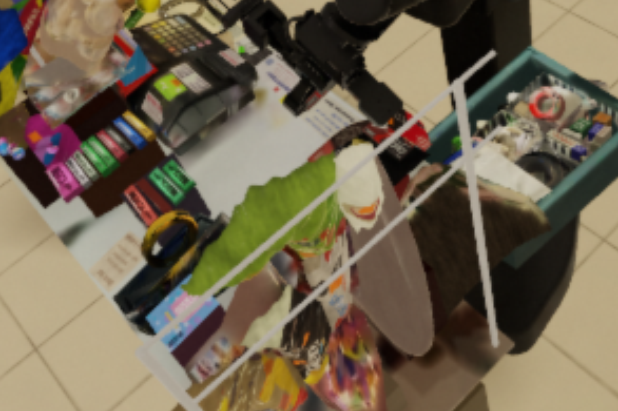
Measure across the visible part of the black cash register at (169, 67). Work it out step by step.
Actual span: about 26.9 cm
Edge pixels: (130, 28), (224, 122)
Span in pixels = sqrt((224 - 130)^2 + (122 - 28)^2) = 133 px
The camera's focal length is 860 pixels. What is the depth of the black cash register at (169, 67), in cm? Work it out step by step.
Depth = focal length * actual span / span in pixels = 860 * 26.9 / 133 = 173.9 cm
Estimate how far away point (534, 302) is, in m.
2.20
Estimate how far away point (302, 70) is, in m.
1.24
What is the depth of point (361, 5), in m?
1.08
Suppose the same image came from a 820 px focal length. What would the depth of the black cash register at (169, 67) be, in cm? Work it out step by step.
Depth = focal length * actual span / span in pixels = 820 * 26.9 / 133 = 165.8 cm
